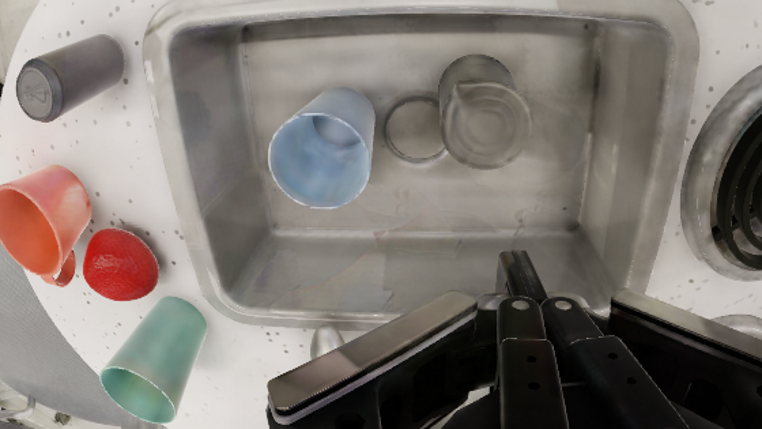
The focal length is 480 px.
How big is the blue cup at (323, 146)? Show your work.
Real span ≈ 4.9 cm
Edge pixels: (270, 142), (371, 151)
Span in pixels = √((371 - 270)² + (151 - 142)²) = 101 px
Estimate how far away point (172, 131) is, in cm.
20.7
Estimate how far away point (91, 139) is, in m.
0.213
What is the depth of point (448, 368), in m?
0.116
